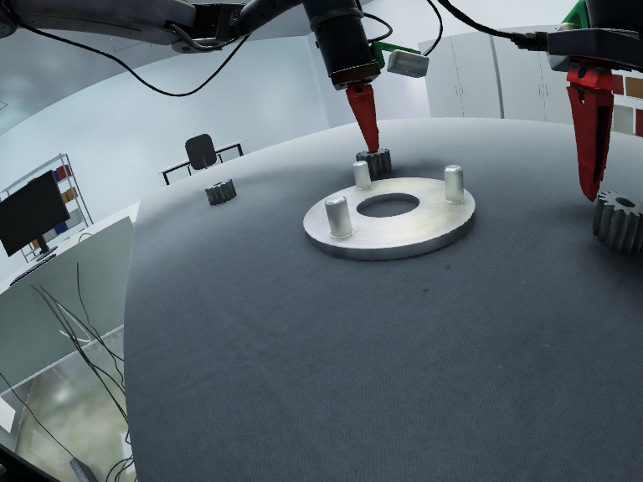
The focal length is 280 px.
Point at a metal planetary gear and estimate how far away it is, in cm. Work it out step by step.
Location: (217, 190)
Edges: (207, 197), (234, 187)
Apparent size = √((234 - 207)² + (197 - 187)²) = 29 px
True size ≈ 4.1 cm
Depth = focal length · true size / apparent size = 280 · 4.1 / 29 = 39.6 cm
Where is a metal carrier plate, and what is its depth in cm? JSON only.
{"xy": [388, 238], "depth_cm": 16.8}
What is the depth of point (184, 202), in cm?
46.0
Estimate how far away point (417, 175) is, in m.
0.29
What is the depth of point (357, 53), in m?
0.25
